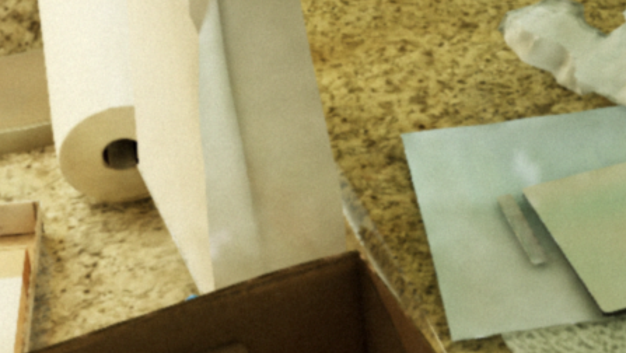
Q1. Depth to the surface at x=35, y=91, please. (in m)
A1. 2.64 metres, roughly.

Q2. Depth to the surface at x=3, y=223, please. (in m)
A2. 2.46 metres, roughly.

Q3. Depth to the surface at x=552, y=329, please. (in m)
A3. 2.07 metres, roughly.

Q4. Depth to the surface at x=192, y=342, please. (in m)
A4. 1.94 metres, roughly.

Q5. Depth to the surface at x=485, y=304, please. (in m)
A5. 2.10 metres, roughly.

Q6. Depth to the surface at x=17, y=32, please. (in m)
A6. 2.74 metres, roughly.

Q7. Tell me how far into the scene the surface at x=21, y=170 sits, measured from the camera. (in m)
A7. Looks like 2.58 metres.

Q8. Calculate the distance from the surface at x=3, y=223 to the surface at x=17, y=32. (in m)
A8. Looks like 0.34 metres.

